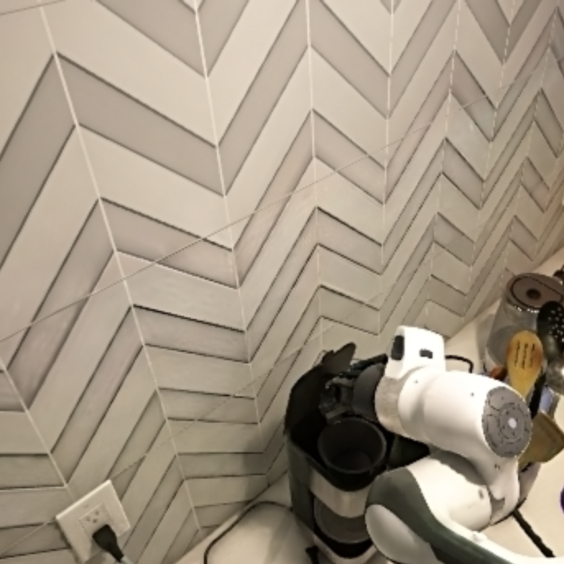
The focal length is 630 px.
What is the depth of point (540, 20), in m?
1.115
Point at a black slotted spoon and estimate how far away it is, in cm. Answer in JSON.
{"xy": [551, 346], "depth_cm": 111.0}
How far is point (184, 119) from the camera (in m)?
0.682
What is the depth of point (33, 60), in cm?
54.5
